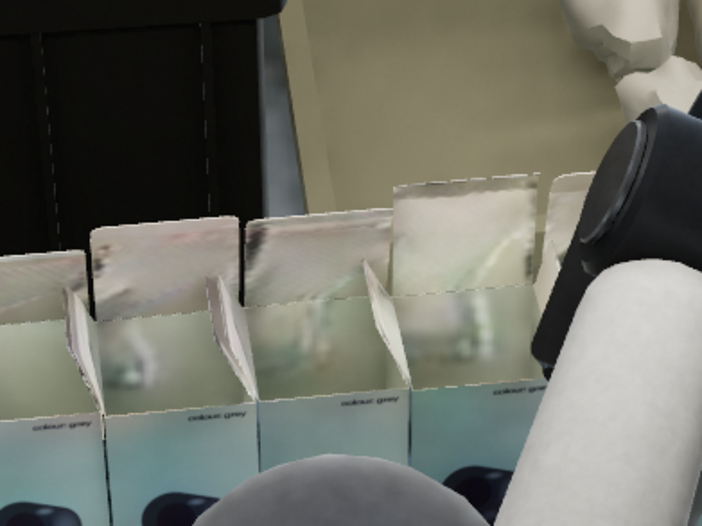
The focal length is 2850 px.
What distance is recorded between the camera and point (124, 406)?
1359 millimetres

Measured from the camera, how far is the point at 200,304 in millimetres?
1324

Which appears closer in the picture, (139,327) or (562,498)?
(562,498)

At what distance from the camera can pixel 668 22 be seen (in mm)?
1711

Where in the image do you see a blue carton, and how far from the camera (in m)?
[11, 514], 1.307 m

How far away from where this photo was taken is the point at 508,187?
130.1cm

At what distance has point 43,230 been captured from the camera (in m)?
1.52

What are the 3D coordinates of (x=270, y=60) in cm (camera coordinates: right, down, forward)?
(-5.0, -12.6, 177.1)

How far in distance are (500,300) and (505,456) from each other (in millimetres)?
77

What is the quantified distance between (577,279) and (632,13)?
0.55m

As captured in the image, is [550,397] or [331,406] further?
[331,406]

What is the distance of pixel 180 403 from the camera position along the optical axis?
1.36 m

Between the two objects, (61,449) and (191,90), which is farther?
(191,90)

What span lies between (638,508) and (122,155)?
0.64m

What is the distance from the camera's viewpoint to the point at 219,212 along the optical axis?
152.7cm

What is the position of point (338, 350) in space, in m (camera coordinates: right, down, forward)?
(-0.006, 0.042, 1.356)

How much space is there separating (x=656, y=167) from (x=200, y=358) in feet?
1.45

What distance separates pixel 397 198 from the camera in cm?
129.6
